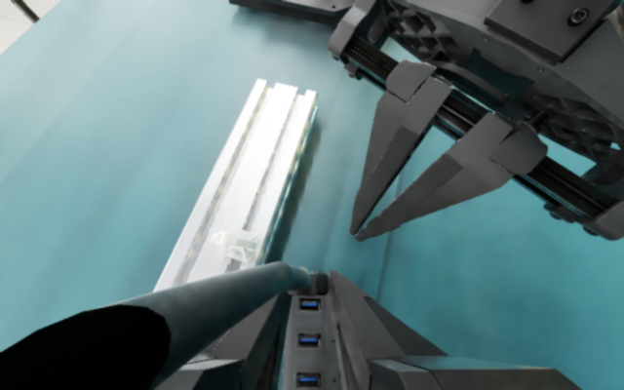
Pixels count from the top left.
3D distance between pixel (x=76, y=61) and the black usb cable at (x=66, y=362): 15.5 inches.
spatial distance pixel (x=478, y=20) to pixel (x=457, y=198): 2.7 inches.
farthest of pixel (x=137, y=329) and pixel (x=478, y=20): Pixel (x=478, y=20).
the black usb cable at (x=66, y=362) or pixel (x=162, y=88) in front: The black usb cable at (x=66, y=362).
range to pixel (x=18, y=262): 7.5 inches.
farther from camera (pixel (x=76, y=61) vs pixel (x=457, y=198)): Pixel (x=76, y=61).
